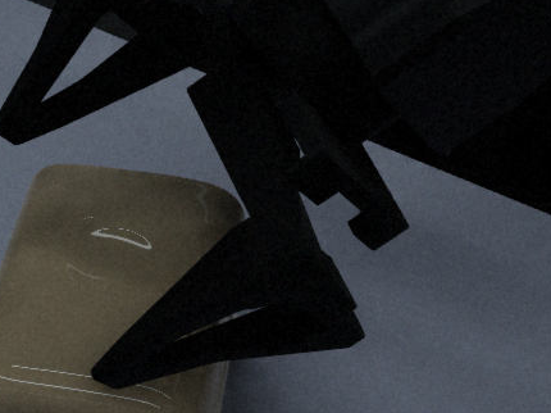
From the lens, pixel <459, 255> is about 637 millimetres away.
Looking through the camera, pixel <267, 154> is about 420 millimetres away.
Of the pair pixel <477, 222> and pixel <206, 60>, the one farther out is pixel <206, 60>.
The camera is separated from pixel <5, 296> by 500 millimetres.
Pixel <460, 25> is at a depth of 410 millimetres.
The camera sees pixel <317, 340> at a depth of 449 millimetres.
